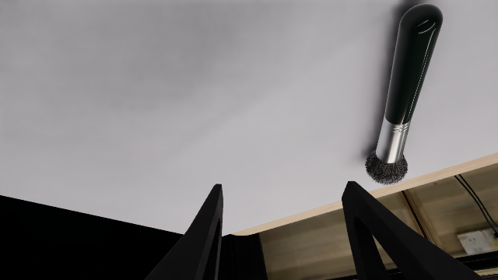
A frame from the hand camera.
Q1. L/R offset to the black makeup brush seen at (x=412, y=66) from the tips?
[A] 0.069m right [B] 0.069m left
A1. [A] 0.069m right

Q2. you're the gripper. is the spot at pixel (x=466, y=148) less than 0.2m from your fingertips?
[A] No [B] Yes
A2. [A] No

Q3. The spot at pixel (x=346, y=64): still ahead of the fingertips after they advance 0.03m in the direction they face?
[A] No [B] Yes
A3. [B] Yes

